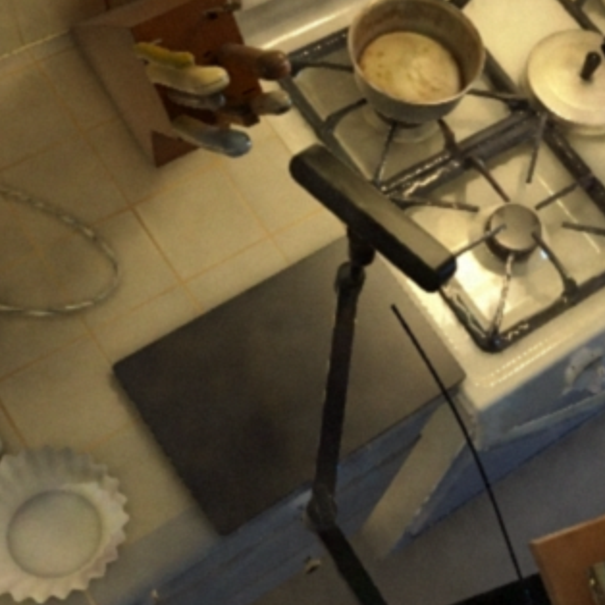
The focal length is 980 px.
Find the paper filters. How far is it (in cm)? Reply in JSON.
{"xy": [39, 525], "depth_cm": 95.1}
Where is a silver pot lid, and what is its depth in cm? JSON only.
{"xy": [592, 106], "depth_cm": 122.5}
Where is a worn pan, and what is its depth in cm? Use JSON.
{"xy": [444, 56], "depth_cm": 122.4}
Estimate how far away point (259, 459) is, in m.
1.001
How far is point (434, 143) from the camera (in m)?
1.243
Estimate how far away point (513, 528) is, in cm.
197.0
